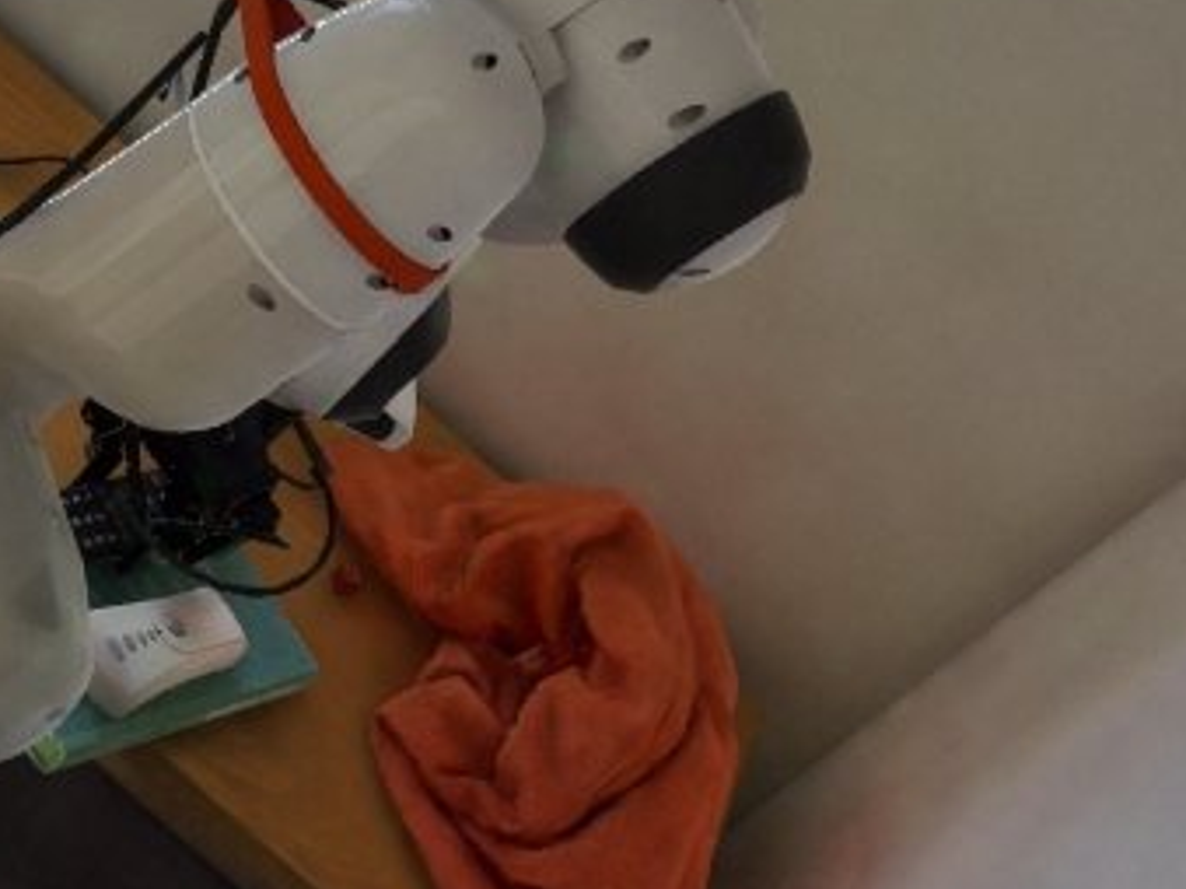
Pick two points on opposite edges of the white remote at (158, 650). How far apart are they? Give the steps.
Real size ≈ 5.3 cm
Endpoints: (136, 602), (174, 685)
Apparent size = √((174 - 136)² + (685 - 602)²) = 91 px
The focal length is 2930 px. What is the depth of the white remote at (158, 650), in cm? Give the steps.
Depth = focal length · real size / apparent size = 2930 · 5.3 / 91 = 170.6 cm
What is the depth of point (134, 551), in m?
1.737
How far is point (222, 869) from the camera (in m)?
2.029
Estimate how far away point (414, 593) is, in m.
1.933
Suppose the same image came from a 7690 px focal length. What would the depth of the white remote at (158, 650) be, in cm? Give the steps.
Depth = focal length · real size / apparent size = 7690 · 5.3 / 91 = 447.9 cm
